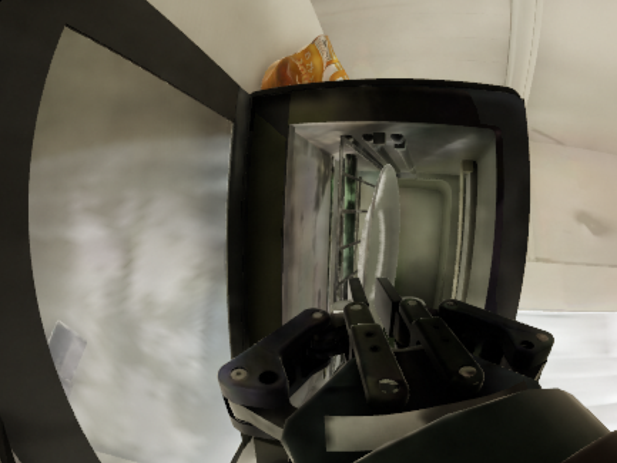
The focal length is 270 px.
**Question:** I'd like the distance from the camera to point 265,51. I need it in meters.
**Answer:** Looks like 0.215 m.

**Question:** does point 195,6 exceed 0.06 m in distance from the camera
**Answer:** Yes.

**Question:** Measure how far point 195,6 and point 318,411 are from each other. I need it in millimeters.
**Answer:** It's about 232 mm.

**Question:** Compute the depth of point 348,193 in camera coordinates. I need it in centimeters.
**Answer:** 26.0 cm, roughly.

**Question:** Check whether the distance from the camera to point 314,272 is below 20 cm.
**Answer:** No.

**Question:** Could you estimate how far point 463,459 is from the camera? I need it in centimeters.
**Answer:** Around 2.4 cm.

